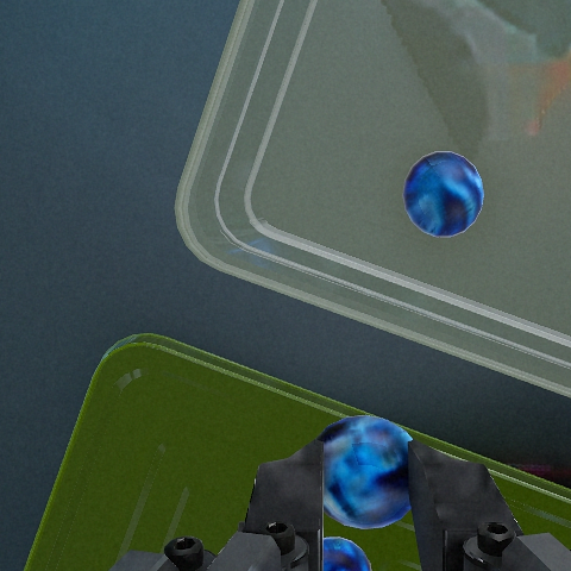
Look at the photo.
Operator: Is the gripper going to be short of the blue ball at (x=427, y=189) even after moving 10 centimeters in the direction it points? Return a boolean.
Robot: False
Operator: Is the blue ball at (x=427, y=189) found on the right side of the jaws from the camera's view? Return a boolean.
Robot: True
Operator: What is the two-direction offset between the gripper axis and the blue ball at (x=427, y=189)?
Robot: 2.3 centimeters to the right, 6.8 centimeters up
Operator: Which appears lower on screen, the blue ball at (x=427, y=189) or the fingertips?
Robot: The fingertips
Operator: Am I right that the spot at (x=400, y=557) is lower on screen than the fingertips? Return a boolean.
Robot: True
